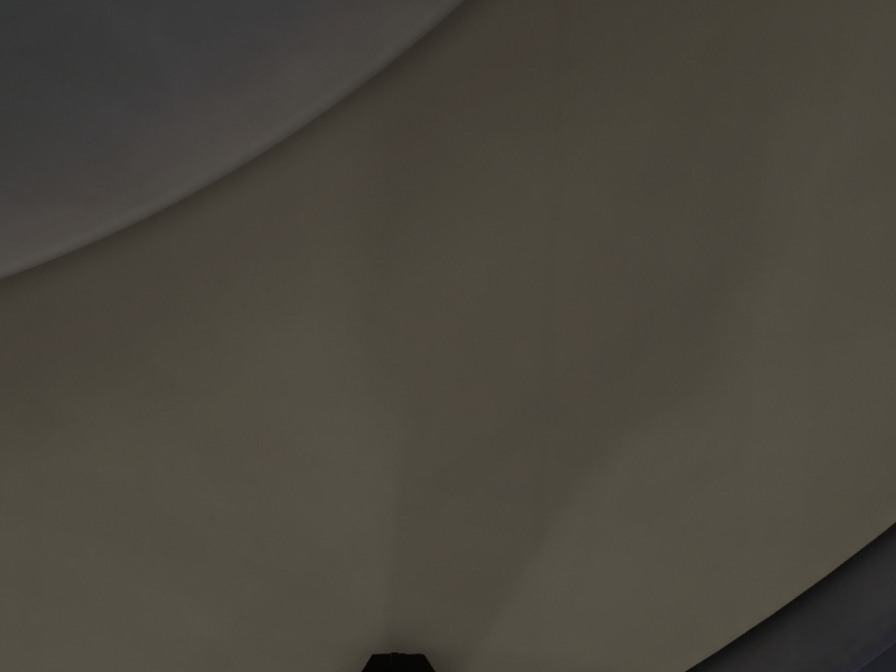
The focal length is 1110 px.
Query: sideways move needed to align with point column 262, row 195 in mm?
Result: Left: 9 mm
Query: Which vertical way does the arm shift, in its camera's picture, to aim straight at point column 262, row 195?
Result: Up
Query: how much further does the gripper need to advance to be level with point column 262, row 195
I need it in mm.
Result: 8 mm
